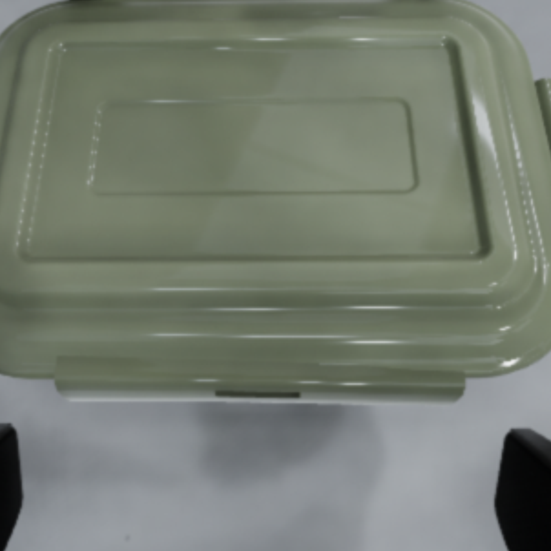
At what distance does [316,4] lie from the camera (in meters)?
0.14

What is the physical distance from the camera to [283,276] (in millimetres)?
112

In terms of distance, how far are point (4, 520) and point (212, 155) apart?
0.09m

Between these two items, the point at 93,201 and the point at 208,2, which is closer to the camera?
the point at 93,201

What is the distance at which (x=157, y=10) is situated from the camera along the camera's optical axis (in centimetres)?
13.8

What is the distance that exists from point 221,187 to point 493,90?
0.220 ft

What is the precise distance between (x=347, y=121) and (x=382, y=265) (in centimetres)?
3.7

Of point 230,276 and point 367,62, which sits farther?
point 367,62

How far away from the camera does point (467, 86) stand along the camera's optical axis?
0.418 ft

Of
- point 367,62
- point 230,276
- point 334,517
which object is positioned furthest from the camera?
point 334,517

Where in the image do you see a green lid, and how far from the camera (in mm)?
(199, 143), 124 mm

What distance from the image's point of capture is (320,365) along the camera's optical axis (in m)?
0.11

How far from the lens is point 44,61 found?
0.13m

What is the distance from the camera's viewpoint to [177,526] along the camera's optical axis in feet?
0.50

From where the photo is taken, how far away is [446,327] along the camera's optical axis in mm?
113

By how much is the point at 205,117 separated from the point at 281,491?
10.3 cm

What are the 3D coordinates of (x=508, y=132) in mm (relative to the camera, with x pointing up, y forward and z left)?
(33, 128, -53)

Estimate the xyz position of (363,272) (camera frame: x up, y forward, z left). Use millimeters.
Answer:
(1, 112, -18)
